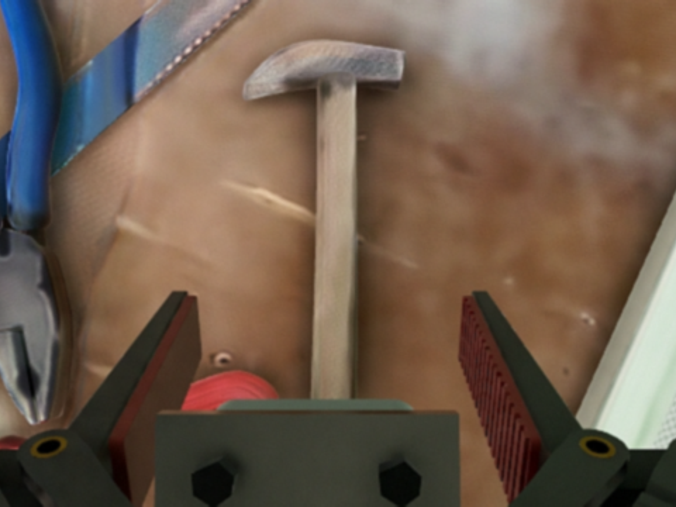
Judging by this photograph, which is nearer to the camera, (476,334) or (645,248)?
(476,334)

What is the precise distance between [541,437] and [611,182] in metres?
0.182

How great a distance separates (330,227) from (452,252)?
0.182 ft

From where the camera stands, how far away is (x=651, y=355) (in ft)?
0.817

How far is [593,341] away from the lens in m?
0.269

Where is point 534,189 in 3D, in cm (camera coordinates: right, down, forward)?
(8.5, -2.8, 27.5)

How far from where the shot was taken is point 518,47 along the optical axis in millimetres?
280

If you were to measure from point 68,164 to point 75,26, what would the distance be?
0.202 feet

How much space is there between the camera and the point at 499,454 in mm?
147

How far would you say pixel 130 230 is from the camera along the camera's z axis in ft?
0.894

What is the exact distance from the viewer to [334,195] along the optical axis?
25.7 cm

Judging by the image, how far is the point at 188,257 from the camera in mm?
272

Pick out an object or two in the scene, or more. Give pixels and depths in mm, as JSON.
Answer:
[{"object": "blue hacksaw blade", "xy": [159, 35], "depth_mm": 277}, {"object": "wooden handled hammer", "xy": [335, 152], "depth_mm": 259}, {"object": "blue handled pliers", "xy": [34, 289], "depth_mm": 254}]

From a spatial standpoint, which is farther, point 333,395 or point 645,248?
point 645,248

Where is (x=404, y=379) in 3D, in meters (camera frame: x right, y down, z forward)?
(0.028, 0.053, 0.267)

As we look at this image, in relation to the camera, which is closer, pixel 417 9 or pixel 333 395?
pixel 333 395

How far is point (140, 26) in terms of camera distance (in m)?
0.277
